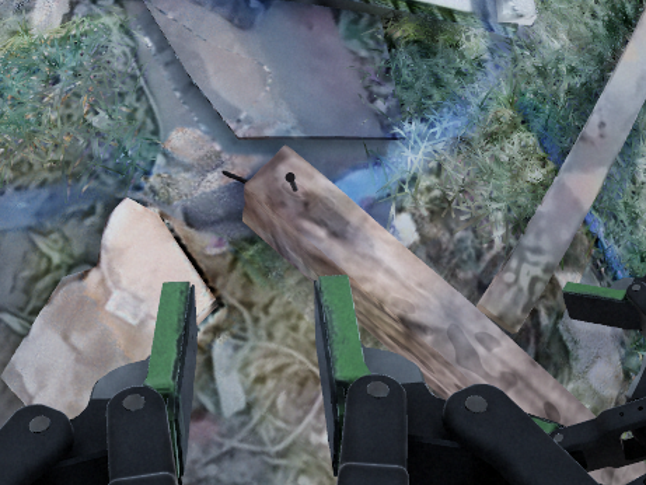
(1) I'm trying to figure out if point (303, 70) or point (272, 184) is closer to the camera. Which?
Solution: point (272, 184)
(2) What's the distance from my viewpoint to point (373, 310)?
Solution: approximately 358 mm
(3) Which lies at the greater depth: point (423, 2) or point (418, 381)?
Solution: point (423, 2)
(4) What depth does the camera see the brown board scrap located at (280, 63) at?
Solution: approximately 436 mm
